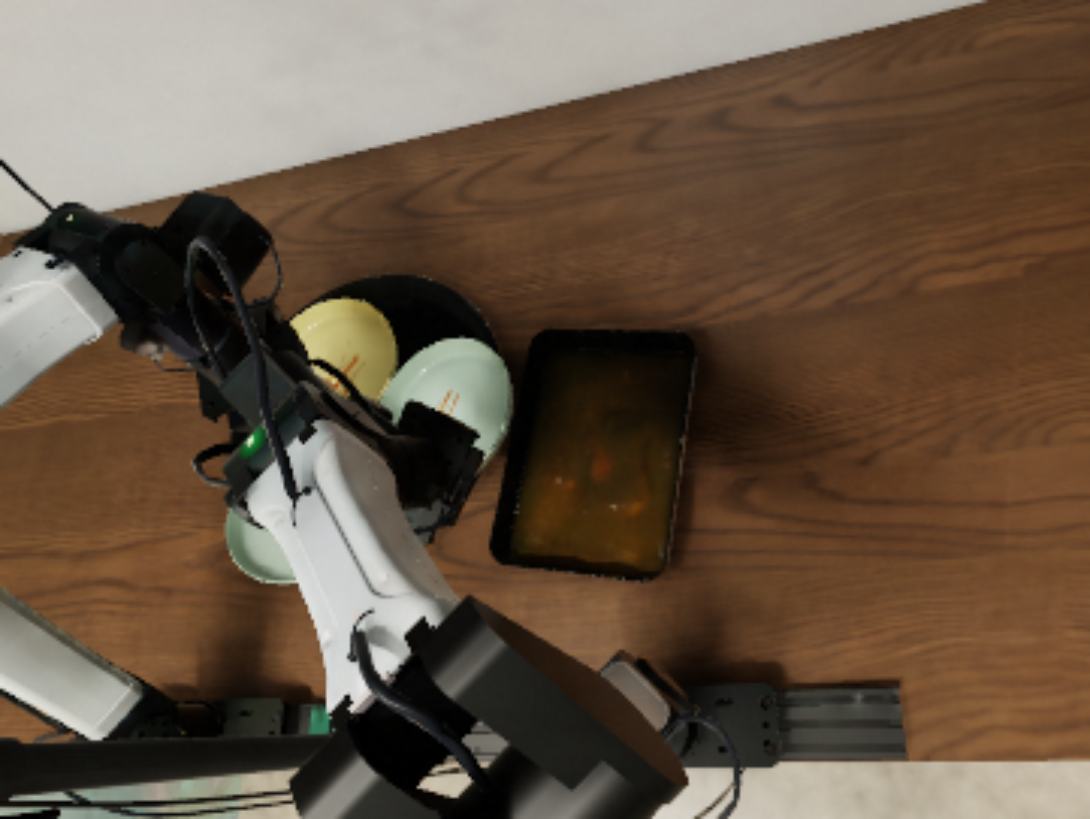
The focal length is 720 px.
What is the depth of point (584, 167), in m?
0.895
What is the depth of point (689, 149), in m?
0.861
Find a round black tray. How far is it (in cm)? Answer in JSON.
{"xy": [442, 318], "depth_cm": 88.4}
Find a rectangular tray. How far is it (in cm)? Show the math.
Position in the image: (623, 388)
Endpoints: (576, 573), (610, 329)
Size in pixels = √((610 − 576)² + (573 − 329)²) = 246 px
Physical size ≈ 26.4 cm
Distance = focal length × physical size ÷ size in pixels = 720 × 26.4 ÷ 246 = 77.3 cm
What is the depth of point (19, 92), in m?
0.902
